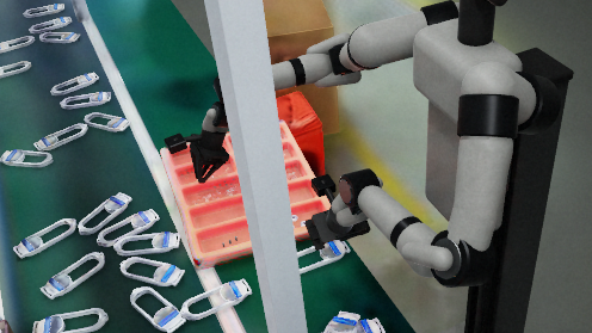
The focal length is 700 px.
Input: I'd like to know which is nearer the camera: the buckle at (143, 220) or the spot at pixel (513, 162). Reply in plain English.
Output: In the depth comparison of the buckle at (143, 220) and the spot at pixel (513, 162), the closer one is the spot at pixel (513, 162).
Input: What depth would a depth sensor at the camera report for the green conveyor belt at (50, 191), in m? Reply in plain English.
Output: The camera sees the green conveyor belt at (50, 191) at a depth of 1.83m.
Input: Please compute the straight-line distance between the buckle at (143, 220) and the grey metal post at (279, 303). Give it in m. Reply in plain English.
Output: Going straight from the buckle at (143, 220) to the grey metal post at (279, 303) covers 0.94m.
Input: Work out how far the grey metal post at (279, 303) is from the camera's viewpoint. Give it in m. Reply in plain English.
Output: As far as I can tell, the grey metal post at (279, 303) is 0.81m from the camera.
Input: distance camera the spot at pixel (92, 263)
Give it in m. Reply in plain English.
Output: As far as I can tell, the spot at pixel (92, 263) is 1.61m from the camera.
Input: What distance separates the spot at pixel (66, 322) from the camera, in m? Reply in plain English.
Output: From where the picture was taken, the spot at pixel (66, 322) is about 1.48m away.
